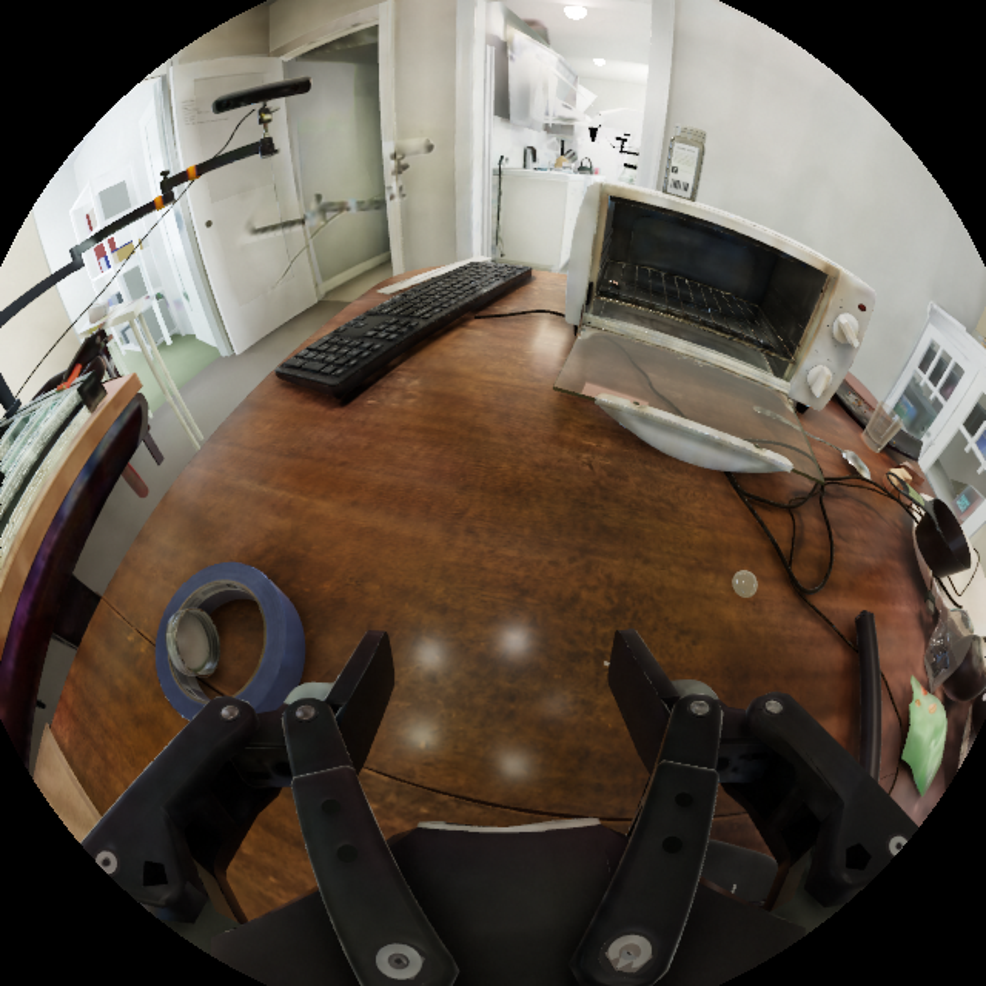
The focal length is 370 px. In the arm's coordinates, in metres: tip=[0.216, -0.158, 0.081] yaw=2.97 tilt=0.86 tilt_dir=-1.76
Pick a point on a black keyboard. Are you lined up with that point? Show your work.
Black keyboard: pixel (413, 319)
Spot straight below the gripper: (494, 688)
Gap right in the image ≈ -0.100 m
Gap up in the image ≈ 0.403 m
Image right, in the arm's axes = (cos(yaw), sin(yaw)) = (cos(2.97), sin(2.97)) = (-0.985, 0.171)
Image up, in the arm's axes = (-sin(yaw), cos(yaw)) = (-0.171, -0.985)
Move = gap right × image right + gap up × image up = -0.100 × (-0.985, 0.171) + 0.403 × (-0.171, -0.985) = (0.030, -0.414) m
Target = tip + move = (0.216, -0.158) + (0.030, -0.414) = (0.246, -0.572) m
Distance to move = √(0.030² + (-0.414)²) = 0.415 m
Lined up (within 0.02 m)? 0.415 ≥ 0.02, so no
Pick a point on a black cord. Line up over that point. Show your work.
Black cord: pixel (794, 580)
Spot straight below the gripper: (494, 688)
Gap right in the image ≈ 0.235 m
Gap up in the image ≈ 0.052 m
Image right, in the arm's axes = (cos(yaw), sin(yaw)) = (cos(2.97), sin(2.97)) = (-0.985, 0.171)
Image up, in the arm's axes = (-sin(yaw), cos(yaw)) = (-0.171, -0.985)
Move = gap right × image right + gap up × image up = 0.235 × (-0.985, 0.171) + 0.052 × (-0.171, -0.985) = (-0.240, -0.011) m
Target = tip + move = (0.216, -0.158) + (-0.240, -0.011) = (-0.024, -0.169) m
Distance to move = √((-0.240)² + (-0.011)²) = 0.240 m
Lined up before moving (within 0.02 m)? 0.240 ≥ 0.02, so no
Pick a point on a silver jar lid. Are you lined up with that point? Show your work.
Silver jar lid: pixel (190, 657)
Spot straight below the gripper: (494, 688)
Gap right in the image ≈ -0.191 m
Gap up in the image ≈ -0.011 m, after correcting for the viewing angle (in raw pixels, the point is above the landing spot)
Image right, in the arm's axes = (cos(yaw), sin(yaw)) = (cos(2.97), sin(2.97)) = (-0.985, 0.171)
Image up, in the arm's axes = (-sin(yaw), cos(yaw)) = (-0.171, -0.985)
Move = gap right × image right + gap up × image up = -0.191 × (-0.985, 0.171) + (-0.011) × (-0.171, -0.985) = (0.190, -0.022) m
Target = tip + move = (0.216, -0.158) + (0.190, -0.022) = (0.406, -0.180) m
Distance to move = √(0.190² + (-0.022)²) = 0.191 m
Lined up (within 0.02 m)? 0.191 ≥ 0.02, so no
